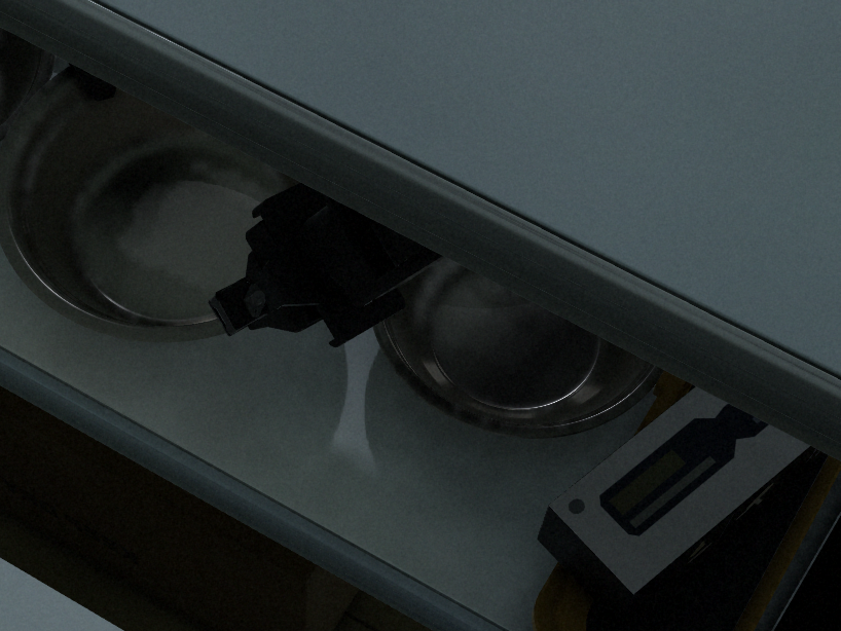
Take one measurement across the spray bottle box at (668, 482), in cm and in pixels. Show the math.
Actual span ≈ 8.8 cm
Opposite edges: (631, 438), (718, 541)
Span in pixels = √((718 - 631)² + (541 - 438)²) = 135 px
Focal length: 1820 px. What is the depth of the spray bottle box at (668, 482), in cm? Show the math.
Distance from the camera = focal length · actual span / span in pixels = 1820 · 8.8 / 135 = 118.6 cm
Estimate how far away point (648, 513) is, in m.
1.110
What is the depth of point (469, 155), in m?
0.806
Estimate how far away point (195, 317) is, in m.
1.288
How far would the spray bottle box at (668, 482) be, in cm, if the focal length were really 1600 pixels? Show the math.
Distance from the camera = focal length · actual span / span in pixels = 1600 · 8.8 / 135 = 104.3 cm
